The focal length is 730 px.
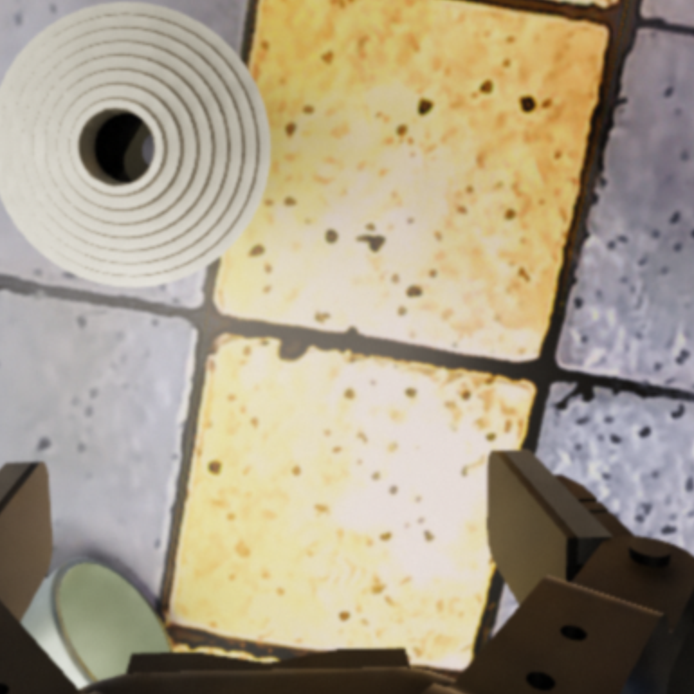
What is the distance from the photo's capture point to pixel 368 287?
32.7 centimetres

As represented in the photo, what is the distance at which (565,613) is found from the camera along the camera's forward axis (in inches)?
3.31

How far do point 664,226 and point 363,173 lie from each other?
13.3 centimetres

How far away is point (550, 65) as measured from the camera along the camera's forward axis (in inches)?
12.27

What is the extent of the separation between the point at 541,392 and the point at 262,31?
0.20 metres

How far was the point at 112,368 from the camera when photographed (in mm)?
324

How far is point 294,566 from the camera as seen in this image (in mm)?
357

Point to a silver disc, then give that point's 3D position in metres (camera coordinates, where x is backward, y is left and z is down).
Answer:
[47,155], at (-0.171, 0.075, -0.048)

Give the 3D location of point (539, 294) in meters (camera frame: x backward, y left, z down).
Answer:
(-0.337, -0.084, -0.025)

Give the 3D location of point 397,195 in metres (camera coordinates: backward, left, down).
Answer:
(-0.318, -0.021, -0.067)

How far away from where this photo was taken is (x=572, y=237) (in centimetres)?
33.2

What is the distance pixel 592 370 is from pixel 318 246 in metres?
0.14

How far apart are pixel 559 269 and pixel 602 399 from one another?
0.06 m

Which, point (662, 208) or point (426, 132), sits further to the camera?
point (662, 208)

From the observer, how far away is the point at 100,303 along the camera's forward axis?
315 mm

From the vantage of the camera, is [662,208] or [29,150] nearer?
[29,150]

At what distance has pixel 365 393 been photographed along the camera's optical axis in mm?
340
